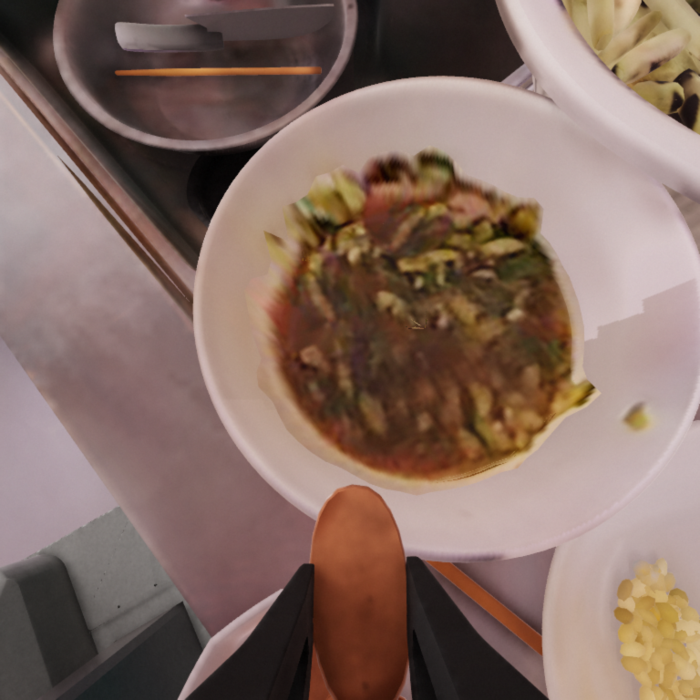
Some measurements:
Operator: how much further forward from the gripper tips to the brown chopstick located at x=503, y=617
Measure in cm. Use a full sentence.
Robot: Counting only the direction the gripper points, the brown chopstick located at x=503, y=617 is ahead of the jaw tips by 7.2 centimeters.
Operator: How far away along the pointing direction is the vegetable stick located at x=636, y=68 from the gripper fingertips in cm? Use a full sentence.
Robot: Along the tool axis, the vegetable stick located at x=636, y=68 sits beyond the tool tip by 11.1 centimeters.
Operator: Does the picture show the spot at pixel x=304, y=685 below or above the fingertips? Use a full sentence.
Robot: In the picture, the spot at pixel x=304, y=685 is below the fingertips.
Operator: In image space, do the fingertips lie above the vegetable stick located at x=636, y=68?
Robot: No.
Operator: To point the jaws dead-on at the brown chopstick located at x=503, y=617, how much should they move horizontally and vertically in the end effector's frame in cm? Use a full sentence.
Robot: The horizontal and vertical correction to target the brown chopstick located at x=503, y=617 is 6.7 centimeters to the right and 9.1 centimeters down.
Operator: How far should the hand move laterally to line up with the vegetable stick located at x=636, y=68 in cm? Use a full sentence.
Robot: The TCP must translate sideways to align with the vegetable stick located at x=636, y=68, by 10.8 centimeters to the right.
